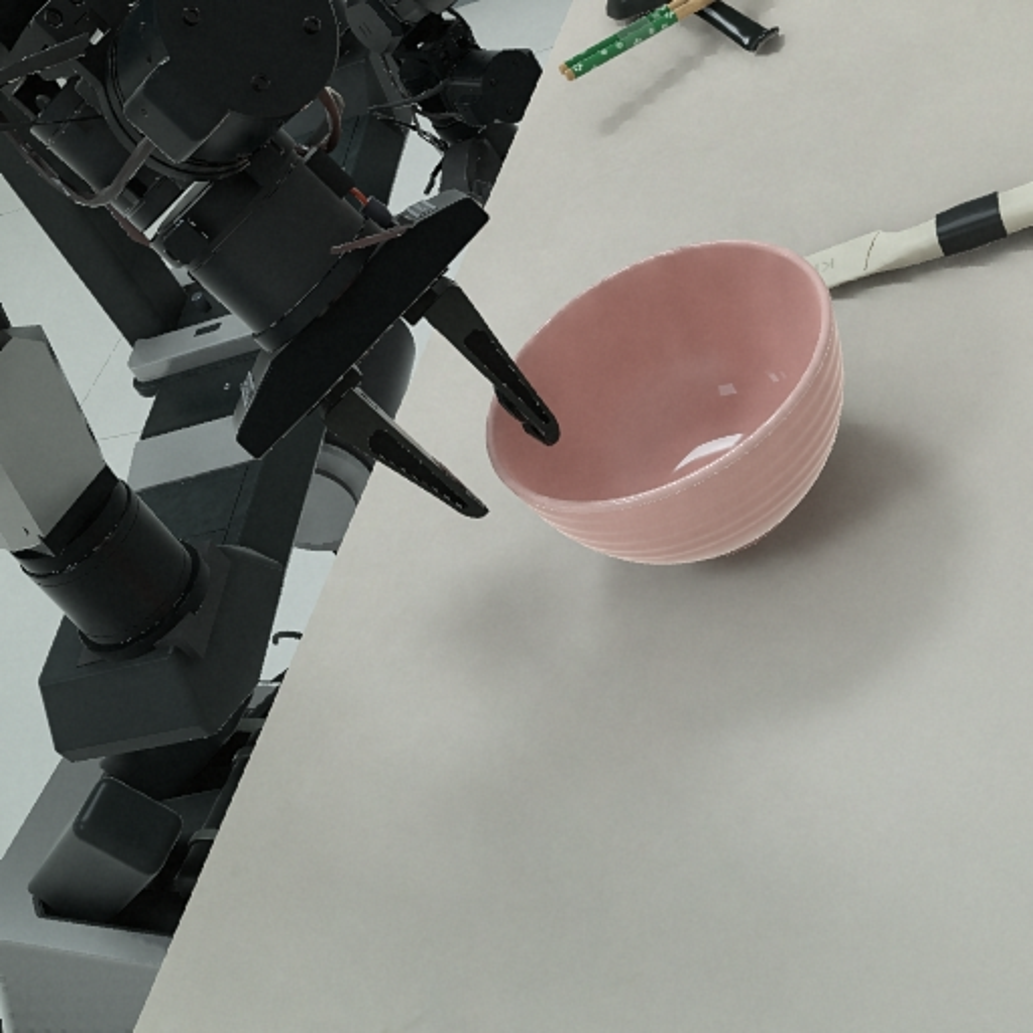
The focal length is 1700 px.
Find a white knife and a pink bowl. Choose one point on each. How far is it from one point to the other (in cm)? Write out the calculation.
White knife: at (892, 251), depth ≈ 72.7 cm
Pink bowl: at (668, 444), depth ≈ 70.7 cm
Gap in the image plane ≈ 12.9 cm
Depth gap = 72.7 - 70.7 = 2.0 cm
Straight-line distance = √(gap in the image plane² + depth gap²) = √(12.9² + 2.0²) = 13.1 cm
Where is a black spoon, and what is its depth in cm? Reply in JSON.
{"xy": [743, 31], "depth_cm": 92.3}
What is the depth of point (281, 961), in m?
0.632
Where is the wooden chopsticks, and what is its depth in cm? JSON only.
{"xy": [594, 57], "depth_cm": 92.7}
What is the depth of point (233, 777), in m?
1.541
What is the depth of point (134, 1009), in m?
1.490
